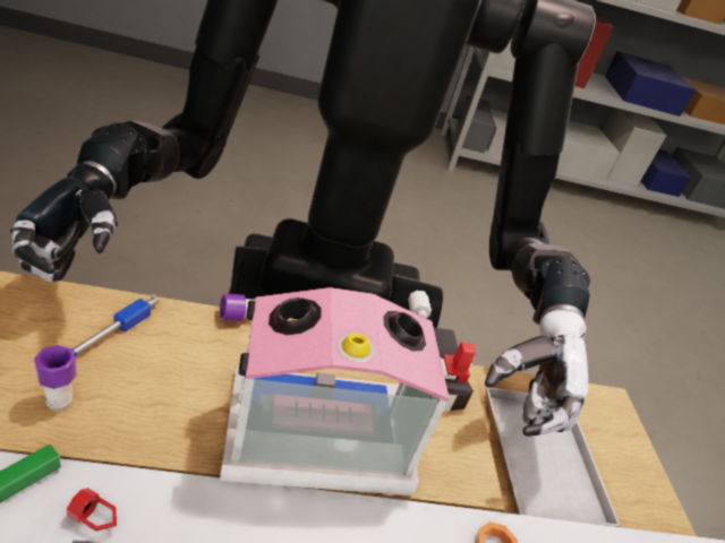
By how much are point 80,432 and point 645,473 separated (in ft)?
2.240

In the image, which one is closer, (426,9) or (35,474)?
(35,474)

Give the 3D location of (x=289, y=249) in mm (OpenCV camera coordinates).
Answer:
(-132, -40, 1078)

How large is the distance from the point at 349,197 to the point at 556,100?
0.340 m

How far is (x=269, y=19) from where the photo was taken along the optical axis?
2.798 feet

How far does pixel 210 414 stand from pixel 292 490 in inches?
4.96

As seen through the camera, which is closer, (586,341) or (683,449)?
(683,449)

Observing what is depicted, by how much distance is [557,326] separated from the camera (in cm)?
71.6

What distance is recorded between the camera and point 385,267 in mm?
1114

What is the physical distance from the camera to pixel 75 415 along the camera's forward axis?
2.013 feet

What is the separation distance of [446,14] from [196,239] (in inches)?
60.78

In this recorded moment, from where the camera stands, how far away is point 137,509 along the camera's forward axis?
55.2cm

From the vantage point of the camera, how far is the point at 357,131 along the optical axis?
87.0cm

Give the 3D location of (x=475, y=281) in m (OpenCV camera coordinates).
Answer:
(0.439, 0.037, 2.321)

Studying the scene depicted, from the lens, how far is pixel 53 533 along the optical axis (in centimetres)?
51.9

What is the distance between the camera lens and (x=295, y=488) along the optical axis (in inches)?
23.90

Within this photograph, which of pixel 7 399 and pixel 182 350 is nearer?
pixel 7 399
